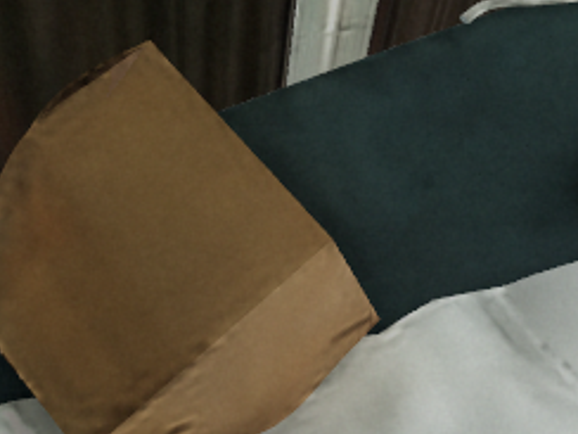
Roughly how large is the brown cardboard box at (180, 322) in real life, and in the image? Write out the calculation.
True span ≈ 15.6 cm
Edges: (28, 130), (266, 431)
Apparent span = sqrt((266 - 28)^2 + (431 - 130)^2) = 384 px
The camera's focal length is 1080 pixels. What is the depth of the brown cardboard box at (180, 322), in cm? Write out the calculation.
Distance from the camera = focal length * true span / apparent span = 1080 * 15.6 / 384 = 43.9 cm
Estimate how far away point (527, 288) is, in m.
0.501
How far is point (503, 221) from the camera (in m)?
0.522
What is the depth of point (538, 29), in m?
0.595
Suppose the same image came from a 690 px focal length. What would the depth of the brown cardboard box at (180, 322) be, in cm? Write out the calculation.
Distance from the camera = focal length * true span / apparent span = 690 * 15.6 / 384 = 28.0 cm
